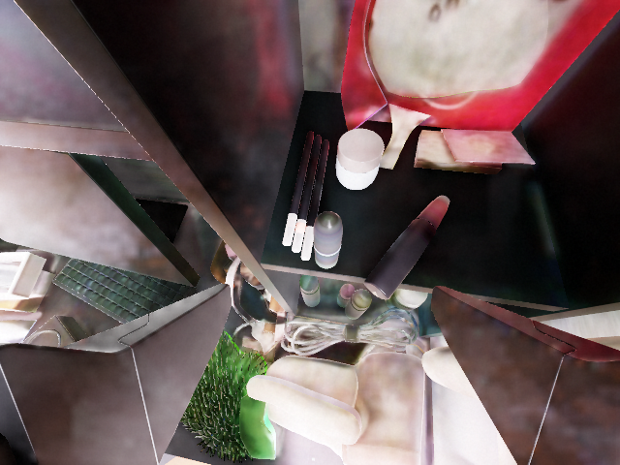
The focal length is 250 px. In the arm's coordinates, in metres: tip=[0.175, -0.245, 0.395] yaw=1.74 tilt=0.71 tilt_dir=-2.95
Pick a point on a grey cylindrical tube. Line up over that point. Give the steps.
Grey cylindrical tube: at (327, 259)
Going straight down, the gripper lands at: (323, 340)
Error right in the picture ≈ 0.001 m
Error up in the picture ≈ 0.043 m
Picture right, in the arm's axes = (cos(yaw), sin(yaw)) = (cos(1.74), sin(1.74)) = (-0.168, 0.986)
Picture up, in the arm's axes = (-sin(yaw), cos(yaw)) = (-0.986, -0.168)
Move = error right × picture right + error up × picture up = 0.001 × (-0.168, 0.986) + 0.043 × (-0.986, -0.168) = (-0.043, -0.006) m
Target = tip + move = (0.175, -0.245) + (-0.043, -0.006) = (0.132, -0.251) m
Distance to move = √((-0.043)² + (-0.006)²) = 0.043 m
Lined up before moving (within 0.02 m)? 0.043 ≥ 0.02, so no
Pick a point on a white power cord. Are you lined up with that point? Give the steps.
White power cord: at (347, 330)
Going straight down, the gripper lands at: (323, 340)
Error right in the picture ≈ 0.042 m
Error up in the picture ≈ 0.015 m
Picture right, in the arm's axes = (cos(yaw), sin(yaw)) = (cos(1.74), sin(1.74)) = (-0.168, 0.986)
Picture up, in the arm's axes = (-sin(yaw), cos(yaw)) = (-0.986, -0.168)
Move = error right × picture right + error up × picture up = 0.042 × (-0.168, 0.986) + 0.015 × (-0.986, -0.168) = (-0.022, 0.039) m
Target = tip + move = (0.175, -0.245) + (-0.022, 0.039) = (0.153, -0.206) m
Distance to move = √((-0.022)² + 0.039²) = 0.045 m
Lined up (within 0.02 m)? 0.045 ≥ 0.02, so no
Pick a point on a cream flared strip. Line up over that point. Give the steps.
Cream flared strip: at (398, 139)
Going straight down, the gripper lands at: (323, 340)
Error right in the picture ≈ 0.072 m
Error up in the picture ≈ 0.170 m
Picture right, in the arm's axes = (cos(yaw), sin(yaw)) = (cos(1.74), sin(1.74)) = (-0.168, 0.986)
Picture up, in the arm's axes = (-sin(yaw), cos(yaw)) = (-0.986, -0.168)
Move = error right × picture right + error up × picture up = 0.072 × (-0.168, 0.986) + 0.170 × (-0.986, -0.168) = (-0.180, 0.042) m
Target = tip + move = (0.175, -0.245) + (-0.180, 0.042) = (-0.005, -0.203) m
Distance to move = √((-0.180)² + 0.042²) = 0.185 m
Lined up before moving (within 0.02 m)? 0.185 ≥ 0.02, so no
